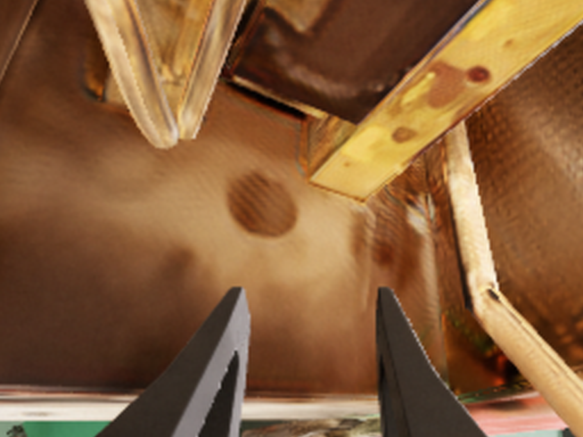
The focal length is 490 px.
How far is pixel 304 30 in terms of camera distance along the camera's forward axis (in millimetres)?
209

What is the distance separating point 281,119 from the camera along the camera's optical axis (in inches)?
13.10

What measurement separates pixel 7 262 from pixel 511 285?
255mm

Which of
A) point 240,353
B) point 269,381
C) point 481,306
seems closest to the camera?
point 240,353

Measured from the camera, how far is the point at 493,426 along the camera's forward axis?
25.0 centimetres

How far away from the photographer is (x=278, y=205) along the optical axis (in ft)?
0.98

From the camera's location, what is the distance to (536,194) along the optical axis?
277mm

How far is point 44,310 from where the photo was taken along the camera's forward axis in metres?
0.22

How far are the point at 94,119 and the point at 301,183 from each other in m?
0.12

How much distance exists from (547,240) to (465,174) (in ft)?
0.19

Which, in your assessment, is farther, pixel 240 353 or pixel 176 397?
pixel 240 353

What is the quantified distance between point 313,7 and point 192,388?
163 millimetres

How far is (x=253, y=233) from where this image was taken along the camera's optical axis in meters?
0.28

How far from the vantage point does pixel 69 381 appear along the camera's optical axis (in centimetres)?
20.9

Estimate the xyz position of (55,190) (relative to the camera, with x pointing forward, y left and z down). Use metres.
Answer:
(0.242, 0.108, -0.013)

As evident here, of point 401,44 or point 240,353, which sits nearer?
point 240,353

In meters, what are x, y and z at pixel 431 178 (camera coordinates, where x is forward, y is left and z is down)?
(0.373, -0.111, -0.031)
